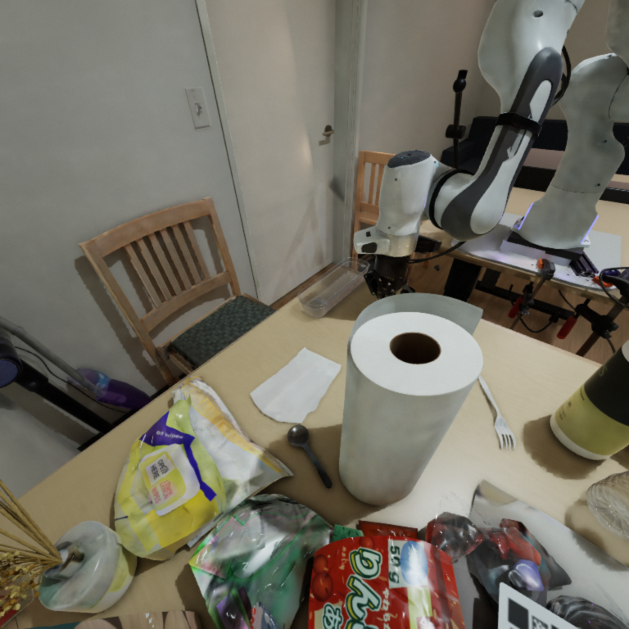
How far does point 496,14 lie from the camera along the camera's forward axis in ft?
1.297

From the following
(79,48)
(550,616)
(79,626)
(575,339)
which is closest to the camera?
(79,626)

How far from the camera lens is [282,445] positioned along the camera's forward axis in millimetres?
470

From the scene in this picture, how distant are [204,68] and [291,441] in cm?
119.9

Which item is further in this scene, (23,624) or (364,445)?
(23,624)

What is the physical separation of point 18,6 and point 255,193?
3.039ft

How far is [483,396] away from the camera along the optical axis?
20.77 inches

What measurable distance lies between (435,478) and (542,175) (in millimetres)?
1399

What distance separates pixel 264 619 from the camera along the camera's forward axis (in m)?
0.291

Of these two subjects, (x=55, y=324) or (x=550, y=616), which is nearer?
(x=550, y=616)

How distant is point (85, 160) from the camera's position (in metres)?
0.806

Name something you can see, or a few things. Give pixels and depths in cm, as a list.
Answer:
- yellow packet [169,478]: 39.8 cm
- dried flowers [69,585]: 28.8 cm
- white paper towel roll [388,417]: 24.7 cm
- wooden chair [142,328]: 103.1 cm

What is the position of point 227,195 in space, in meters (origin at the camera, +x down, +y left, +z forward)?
(-0.514, 0.376, 1.198)

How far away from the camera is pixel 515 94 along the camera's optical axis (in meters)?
0.390

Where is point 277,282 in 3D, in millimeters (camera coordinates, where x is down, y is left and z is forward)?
(-222, 256, 1904)

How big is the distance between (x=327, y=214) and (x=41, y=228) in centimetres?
159.0

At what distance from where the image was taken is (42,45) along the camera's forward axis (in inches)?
26.22

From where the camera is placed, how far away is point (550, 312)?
1701mm
